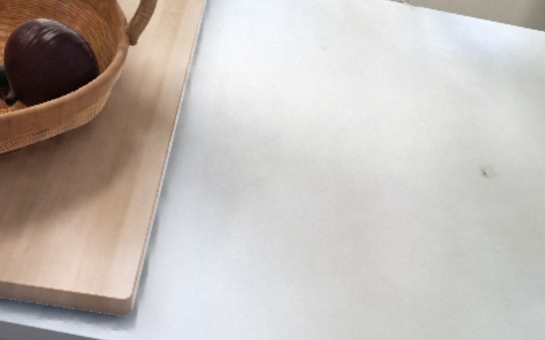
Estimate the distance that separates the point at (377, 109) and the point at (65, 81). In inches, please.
13.6in
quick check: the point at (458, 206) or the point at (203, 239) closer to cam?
The point at (203, 239)
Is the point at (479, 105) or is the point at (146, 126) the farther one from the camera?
The point at (479, 105)
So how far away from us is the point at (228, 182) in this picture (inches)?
23.7in
